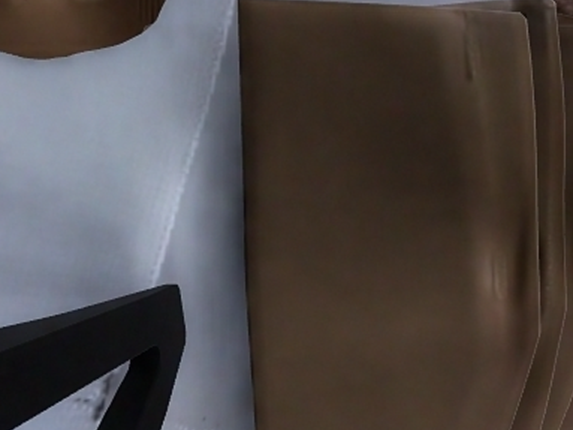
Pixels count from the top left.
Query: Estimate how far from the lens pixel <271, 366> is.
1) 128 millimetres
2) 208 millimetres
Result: 1) 128 millimetres
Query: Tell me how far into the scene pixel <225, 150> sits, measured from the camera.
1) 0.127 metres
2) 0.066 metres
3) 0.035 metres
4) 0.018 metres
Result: 1) 0.127 metres
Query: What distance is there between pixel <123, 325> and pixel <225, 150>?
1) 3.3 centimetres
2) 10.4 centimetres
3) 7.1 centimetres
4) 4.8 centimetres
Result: 4) 4.8 centimetres
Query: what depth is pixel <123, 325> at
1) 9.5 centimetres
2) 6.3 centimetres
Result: 1) 9.5 centimetres
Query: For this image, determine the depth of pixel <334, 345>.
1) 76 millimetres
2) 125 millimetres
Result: 2) 125 millimetres
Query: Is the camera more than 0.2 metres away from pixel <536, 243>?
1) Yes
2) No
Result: 2) No
